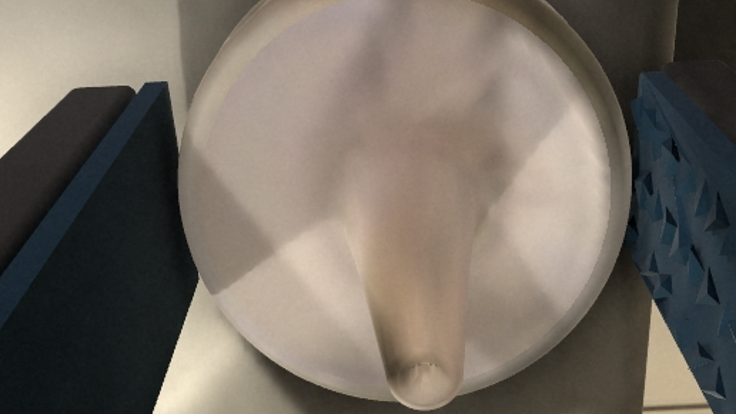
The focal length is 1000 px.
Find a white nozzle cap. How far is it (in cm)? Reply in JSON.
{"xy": [482, 132], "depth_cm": 8.7}
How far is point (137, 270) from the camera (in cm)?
7.6
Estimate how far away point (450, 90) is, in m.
0.085
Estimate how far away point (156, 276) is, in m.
0.082
